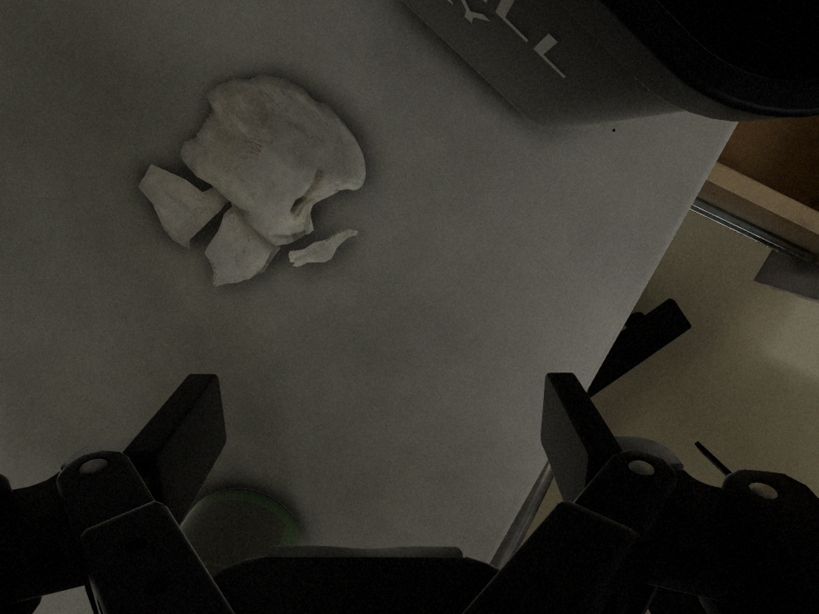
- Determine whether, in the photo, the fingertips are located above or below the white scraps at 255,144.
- below
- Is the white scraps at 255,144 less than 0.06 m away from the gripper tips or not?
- no
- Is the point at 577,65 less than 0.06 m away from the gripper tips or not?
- no
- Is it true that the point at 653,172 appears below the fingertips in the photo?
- no
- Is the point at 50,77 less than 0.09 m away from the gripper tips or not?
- no
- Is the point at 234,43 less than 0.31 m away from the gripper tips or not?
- yes
